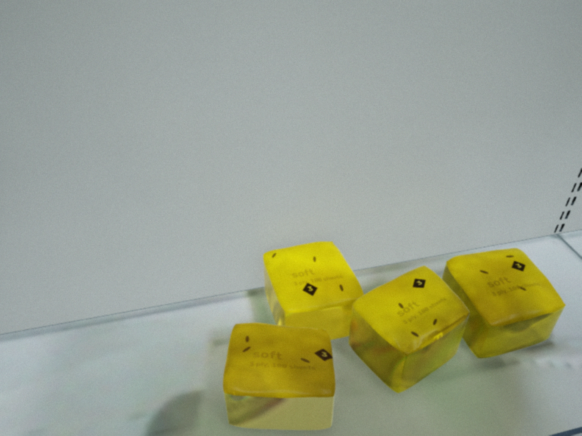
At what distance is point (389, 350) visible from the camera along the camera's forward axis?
51.0 cm

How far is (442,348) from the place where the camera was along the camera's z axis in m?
0.532

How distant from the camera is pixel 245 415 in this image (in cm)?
48.9

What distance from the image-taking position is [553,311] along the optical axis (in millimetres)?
548

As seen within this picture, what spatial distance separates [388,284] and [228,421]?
22.5 centimetres

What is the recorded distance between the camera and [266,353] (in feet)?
1.625

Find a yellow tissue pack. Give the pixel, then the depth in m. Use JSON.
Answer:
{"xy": [423, 326], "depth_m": 0.509}

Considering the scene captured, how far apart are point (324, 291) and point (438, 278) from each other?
0.132 meters

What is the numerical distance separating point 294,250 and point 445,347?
0.678ft

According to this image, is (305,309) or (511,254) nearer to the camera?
(305,309)

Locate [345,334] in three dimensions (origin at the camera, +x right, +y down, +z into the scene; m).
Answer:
(0.065, 0.140, 0.592)

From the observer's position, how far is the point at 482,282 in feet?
1.879

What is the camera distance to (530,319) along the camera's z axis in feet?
1.783

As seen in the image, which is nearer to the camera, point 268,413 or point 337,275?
point 268,413

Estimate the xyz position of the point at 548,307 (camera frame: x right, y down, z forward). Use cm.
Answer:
(28.4, 9.9, 54.7)

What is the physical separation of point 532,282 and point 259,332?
31.9 centimetres

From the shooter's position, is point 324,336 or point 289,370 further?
point 324,336

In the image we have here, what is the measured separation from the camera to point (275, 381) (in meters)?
0.472
